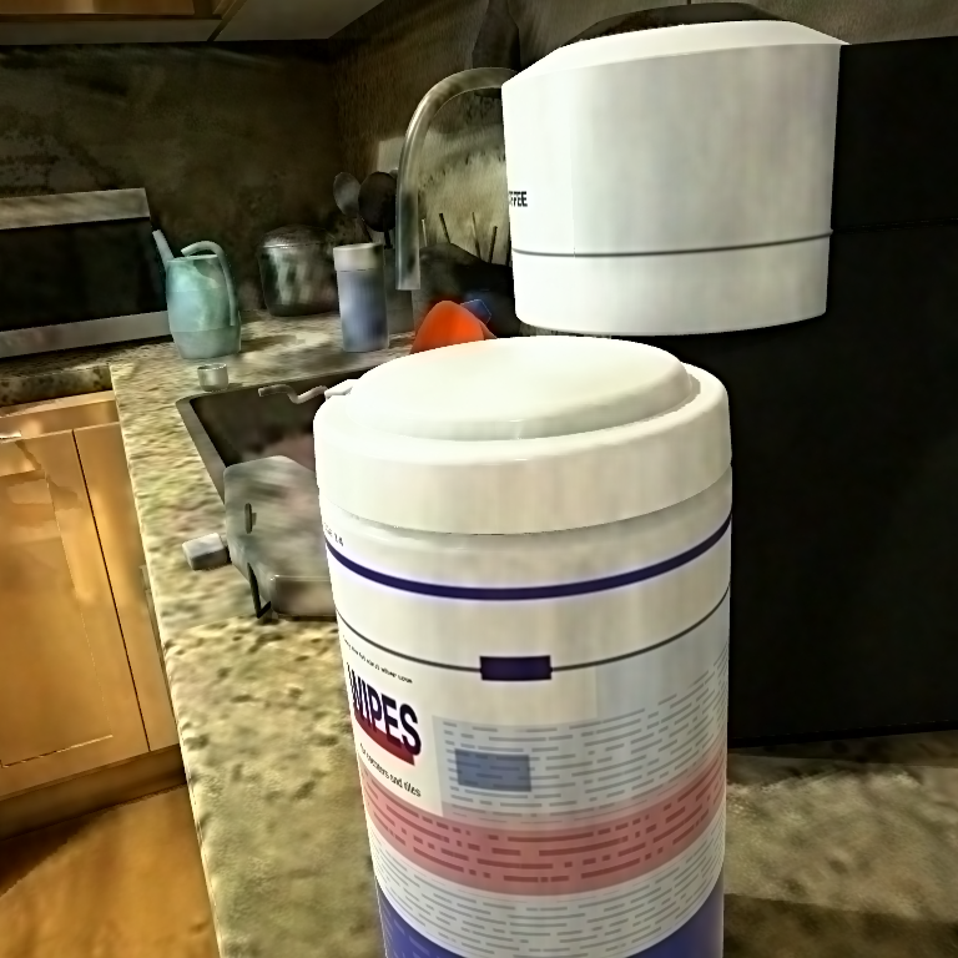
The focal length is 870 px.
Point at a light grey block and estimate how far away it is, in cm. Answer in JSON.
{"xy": [213, 546], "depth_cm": 66.0}
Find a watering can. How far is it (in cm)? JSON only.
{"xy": [207, 297], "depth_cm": 146.0}
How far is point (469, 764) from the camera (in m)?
0.203
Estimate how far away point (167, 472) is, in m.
0.892
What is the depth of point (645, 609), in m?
0.193
